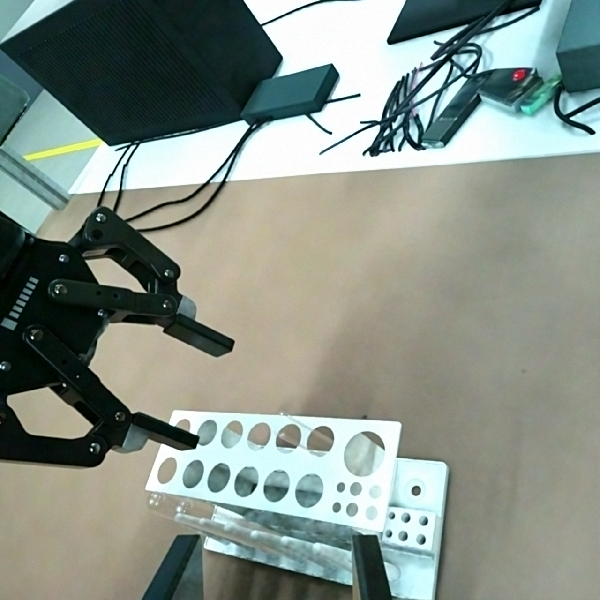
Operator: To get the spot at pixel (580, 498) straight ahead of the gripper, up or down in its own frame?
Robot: down
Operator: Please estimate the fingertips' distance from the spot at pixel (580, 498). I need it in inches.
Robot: approx. 11.9 in
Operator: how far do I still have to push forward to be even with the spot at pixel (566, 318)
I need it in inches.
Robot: approx. 11.8 in
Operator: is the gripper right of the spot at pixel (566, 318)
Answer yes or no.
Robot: no
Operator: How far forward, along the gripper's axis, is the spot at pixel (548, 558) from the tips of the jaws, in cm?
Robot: approx. 21.6 cm
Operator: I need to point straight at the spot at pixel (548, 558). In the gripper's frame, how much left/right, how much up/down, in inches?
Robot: right: 6.6 in, then down: 4.0 in
